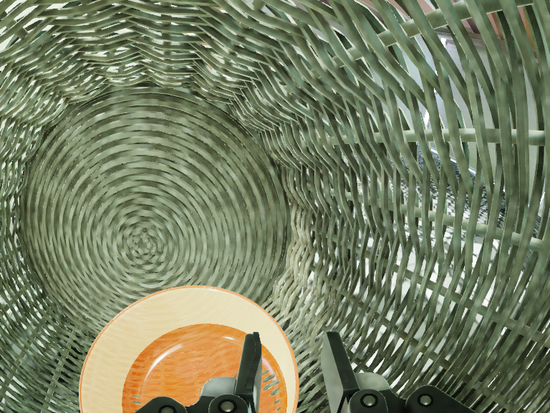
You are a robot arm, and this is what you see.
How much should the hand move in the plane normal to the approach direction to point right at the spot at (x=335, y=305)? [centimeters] The gripper should go 2.4cm to the right and 1.2cm up.
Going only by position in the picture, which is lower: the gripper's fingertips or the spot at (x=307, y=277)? In the picture, the gripper's fingertips appear lower than the spot at (x=307, y=277).
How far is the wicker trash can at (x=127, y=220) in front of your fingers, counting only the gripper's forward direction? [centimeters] Approximately 2.8cm.
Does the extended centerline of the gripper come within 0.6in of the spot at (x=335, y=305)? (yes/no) no
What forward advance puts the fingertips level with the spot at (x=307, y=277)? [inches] Still 1.6in.
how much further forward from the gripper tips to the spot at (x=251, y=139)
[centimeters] Approximately 4.8cm.
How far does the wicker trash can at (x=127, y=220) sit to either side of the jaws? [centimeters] About 9.1cm to the left, I think.
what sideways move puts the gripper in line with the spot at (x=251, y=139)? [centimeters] Estimate: 2.1cm to the left.
